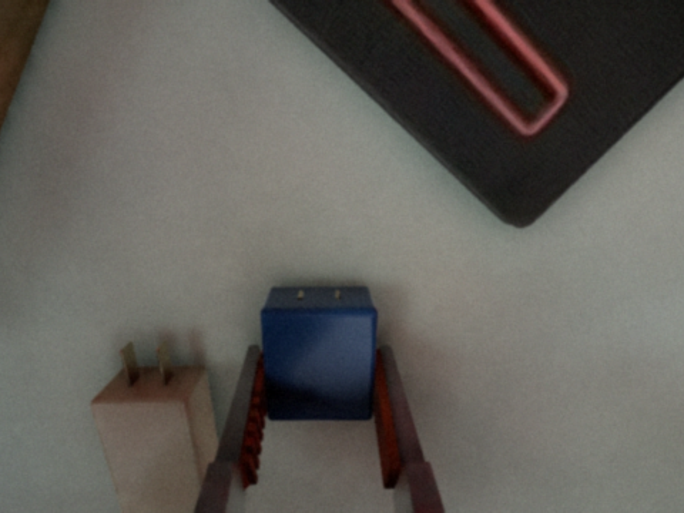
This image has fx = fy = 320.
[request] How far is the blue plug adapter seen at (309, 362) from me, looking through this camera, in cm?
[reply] 10.4 centimeters.
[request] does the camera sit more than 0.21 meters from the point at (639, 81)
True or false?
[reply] False.
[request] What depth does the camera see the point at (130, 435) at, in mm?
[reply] 108 millimeters.
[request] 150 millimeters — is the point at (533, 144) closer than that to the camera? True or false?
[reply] True.
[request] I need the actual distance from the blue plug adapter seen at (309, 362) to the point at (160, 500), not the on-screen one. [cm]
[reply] 8.4 centimeters.
